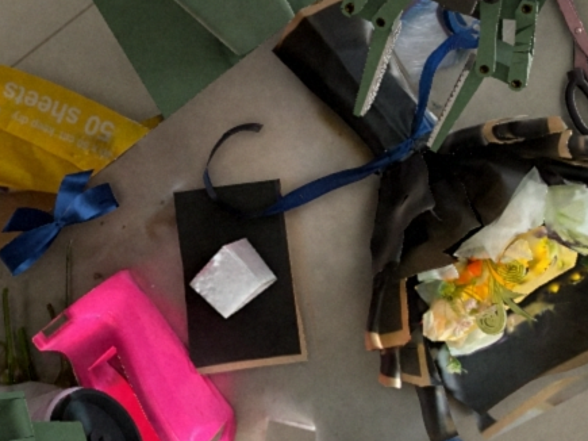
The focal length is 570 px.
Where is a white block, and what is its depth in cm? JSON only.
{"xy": [225, 276], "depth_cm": 53.2}
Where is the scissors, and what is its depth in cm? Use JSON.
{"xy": [585, 48], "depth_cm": 57.4}
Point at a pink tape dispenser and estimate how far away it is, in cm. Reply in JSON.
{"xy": [123, 355], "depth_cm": 51.8}
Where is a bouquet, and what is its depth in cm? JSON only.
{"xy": [500, 319], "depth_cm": 47.5}
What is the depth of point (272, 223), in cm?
58.4
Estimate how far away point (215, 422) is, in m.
0.542
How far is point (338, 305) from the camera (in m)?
0.577
